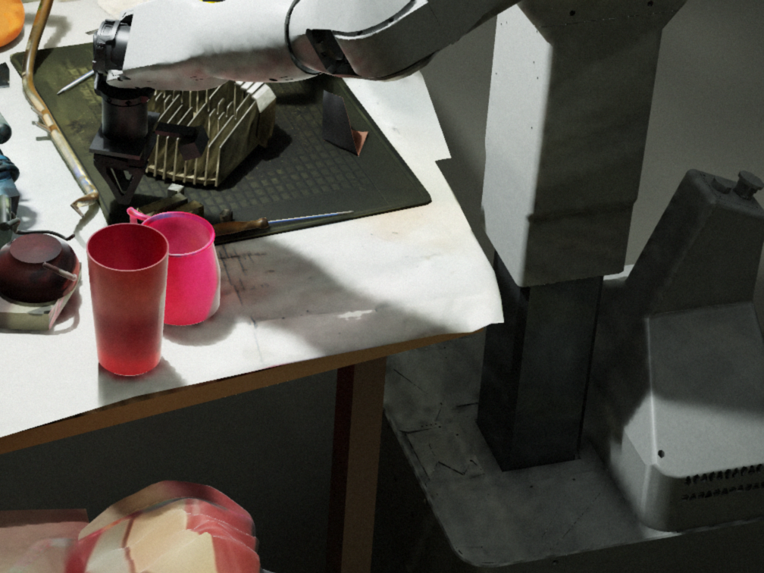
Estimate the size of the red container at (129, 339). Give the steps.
True span ≈ 18.1 cm
Opposite edges: (127, 222), (127, 375)
Span in the image = 375 - 222 = 153 px
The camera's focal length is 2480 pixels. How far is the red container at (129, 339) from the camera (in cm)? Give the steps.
Depth = focal length * true span / span in the image = 2480 * 18.1 / 153 = 293.4 cm
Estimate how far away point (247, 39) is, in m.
2.83
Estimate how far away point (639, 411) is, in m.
3.48
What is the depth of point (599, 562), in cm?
347.9
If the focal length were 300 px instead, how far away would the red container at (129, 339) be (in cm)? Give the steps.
Depth = focal length * true span / span in the image = 300 * 18.1 / 153 = 35.5 cm
